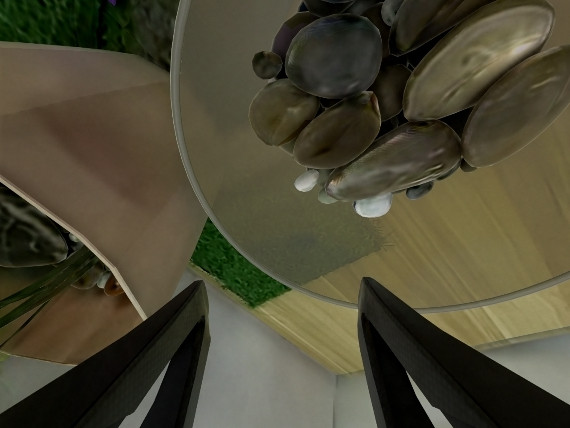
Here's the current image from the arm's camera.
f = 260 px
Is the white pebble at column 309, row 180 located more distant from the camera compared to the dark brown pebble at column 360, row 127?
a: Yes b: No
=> a
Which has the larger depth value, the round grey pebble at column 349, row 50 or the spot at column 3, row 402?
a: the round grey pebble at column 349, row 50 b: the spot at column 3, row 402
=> b
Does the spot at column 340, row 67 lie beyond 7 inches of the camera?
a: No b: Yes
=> a
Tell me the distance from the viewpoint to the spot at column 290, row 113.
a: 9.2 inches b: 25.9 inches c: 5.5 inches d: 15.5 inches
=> c
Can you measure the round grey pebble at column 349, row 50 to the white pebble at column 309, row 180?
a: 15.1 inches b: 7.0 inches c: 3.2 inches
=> c
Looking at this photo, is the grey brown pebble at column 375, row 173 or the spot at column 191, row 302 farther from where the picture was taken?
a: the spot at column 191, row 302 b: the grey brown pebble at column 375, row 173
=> b
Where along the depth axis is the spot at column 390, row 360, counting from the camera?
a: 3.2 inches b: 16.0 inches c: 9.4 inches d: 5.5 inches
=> a
